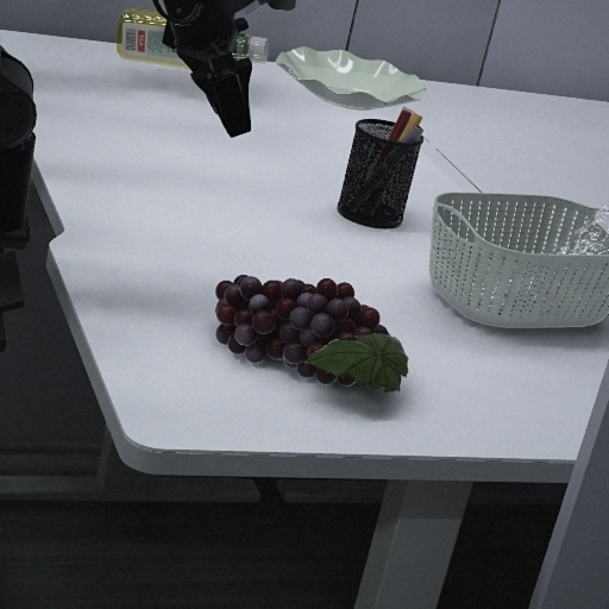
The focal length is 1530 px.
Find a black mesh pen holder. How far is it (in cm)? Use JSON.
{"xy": [372, 195], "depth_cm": 180.3}
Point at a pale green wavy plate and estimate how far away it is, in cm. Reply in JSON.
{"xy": [377, 79], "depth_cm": 235.8}
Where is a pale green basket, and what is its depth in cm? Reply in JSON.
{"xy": [592, 295], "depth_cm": 162.7}
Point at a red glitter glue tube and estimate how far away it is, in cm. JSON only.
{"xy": [394, 137], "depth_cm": 183.1}
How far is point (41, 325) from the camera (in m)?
2.53
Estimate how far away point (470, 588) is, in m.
2.54
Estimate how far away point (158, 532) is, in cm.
249.4
